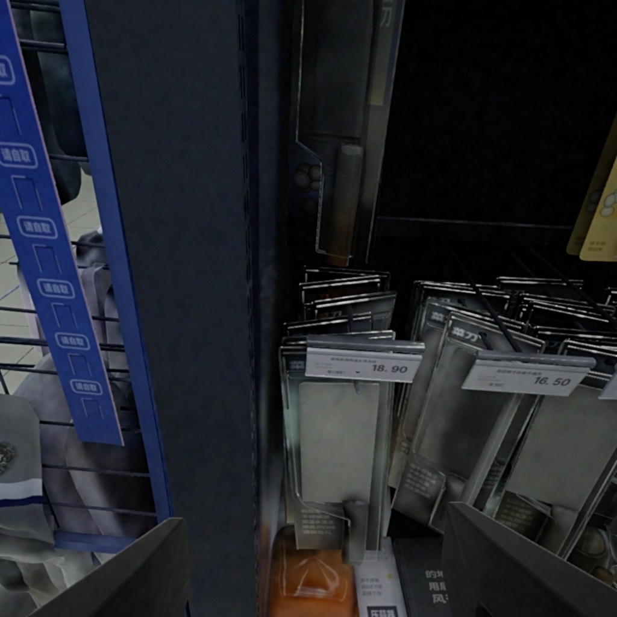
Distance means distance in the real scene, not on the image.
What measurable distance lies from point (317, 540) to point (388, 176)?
0.58 meters

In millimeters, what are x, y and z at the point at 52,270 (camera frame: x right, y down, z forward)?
(-182, -27, 307)

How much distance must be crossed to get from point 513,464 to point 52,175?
0.58 meters

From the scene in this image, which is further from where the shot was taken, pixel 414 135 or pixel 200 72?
pixel 414 135

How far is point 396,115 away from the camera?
0.69 m

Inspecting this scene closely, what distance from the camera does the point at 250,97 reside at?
0.33 meters

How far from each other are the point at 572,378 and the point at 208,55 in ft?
1.25

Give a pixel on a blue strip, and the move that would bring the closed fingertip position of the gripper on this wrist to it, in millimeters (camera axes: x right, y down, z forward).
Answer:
(52,258), offset (-180, -76, 227)

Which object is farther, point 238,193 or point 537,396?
point 537,396

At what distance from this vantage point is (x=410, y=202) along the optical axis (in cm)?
75.9

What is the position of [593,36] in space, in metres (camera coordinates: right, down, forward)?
(0.419, -0.399, 0.635)

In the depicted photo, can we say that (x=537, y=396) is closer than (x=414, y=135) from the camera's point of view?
Yes

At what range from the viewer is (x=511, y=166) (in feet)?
2.38

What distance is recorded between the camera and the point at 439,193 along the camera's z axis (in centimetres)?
75.1

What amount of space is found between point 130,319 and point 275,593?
0.48m

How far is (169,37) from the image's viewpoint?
24.0 cm

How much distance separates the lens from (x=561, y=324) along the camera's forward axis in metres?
0.53

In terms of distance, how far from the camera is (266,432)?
478 millimetres
